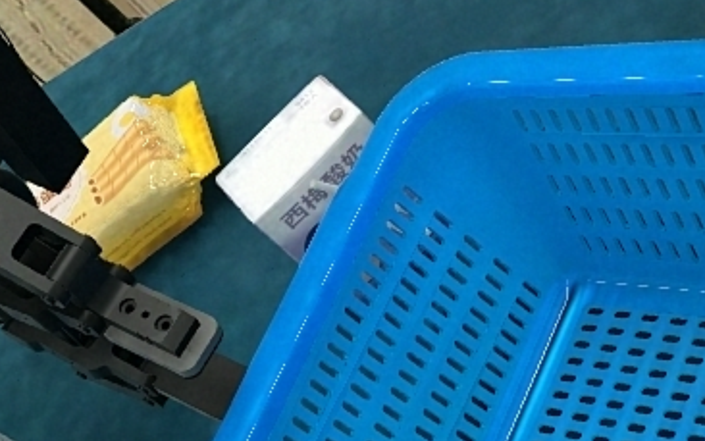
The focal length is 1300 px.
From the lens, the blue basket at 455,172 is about 0.499 metres away.
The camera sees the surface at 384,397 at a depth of 0.478 metres.
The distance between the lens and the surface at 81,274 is 0.440 metres.
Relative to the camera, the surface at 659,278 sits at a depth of 0.502 metres.
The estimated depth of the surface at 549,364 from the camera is 0.514 metres.
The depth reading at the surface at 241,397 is 0.453 metres.
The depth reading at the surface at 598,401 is 0.491 metres.
